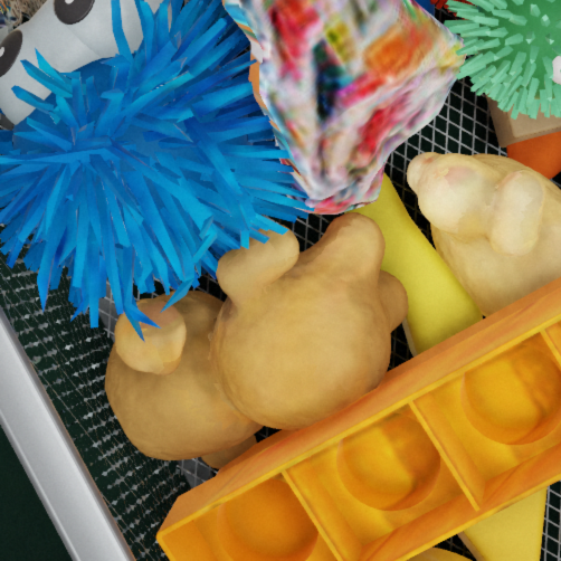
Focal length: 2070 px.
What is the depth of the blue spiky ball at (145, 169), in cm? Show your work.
Real size ≈ 6.5 cm
Edge pixels: (31, 18), (217, 264)
Apparent size = √((217 − 31)² + (264 − 18)²) = 308 px
Distance = focal length × real size / apparent size = 2070 × 6.5 / 308 = 43.7 cm
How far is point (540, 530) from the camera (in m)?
0.460
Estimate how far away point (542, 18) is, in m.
0.431
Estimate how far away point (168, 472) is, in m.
0.476
